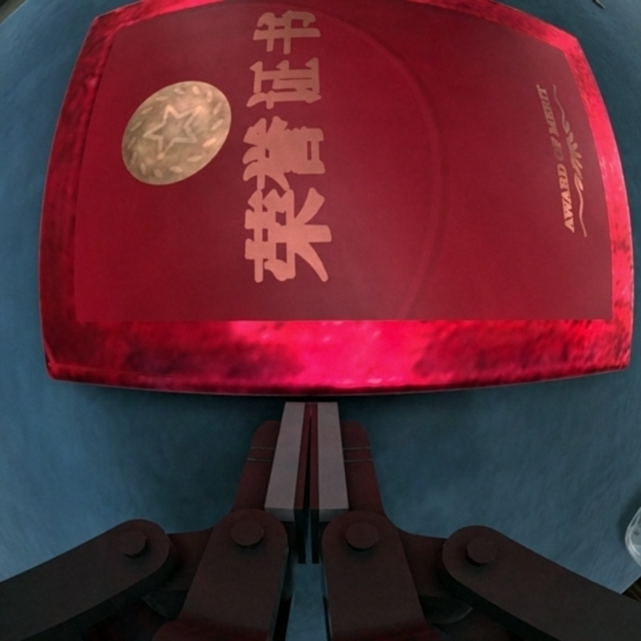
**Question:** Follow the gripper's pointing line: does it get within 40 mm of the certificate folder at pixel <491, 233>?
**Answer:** no

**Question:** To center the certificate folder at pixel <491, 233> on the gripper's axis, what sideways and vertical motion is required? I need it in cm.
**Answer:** right 4.9 cm, then up 5.5 cm

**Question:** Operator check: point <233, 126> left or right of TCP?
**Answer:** left

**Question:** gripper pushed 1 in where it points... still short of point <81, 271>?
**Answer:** no

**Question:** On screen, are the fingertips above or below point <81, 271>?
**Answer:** below

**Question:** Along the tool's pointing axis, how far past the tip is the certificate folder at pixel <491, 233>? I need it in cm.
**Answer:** 1.4 cm

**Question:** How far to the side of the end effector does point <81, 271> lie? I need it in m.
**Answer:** left 0.070 m

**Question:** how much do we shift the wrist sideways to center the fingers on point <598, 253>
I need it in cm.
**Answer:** right 9.7 cm

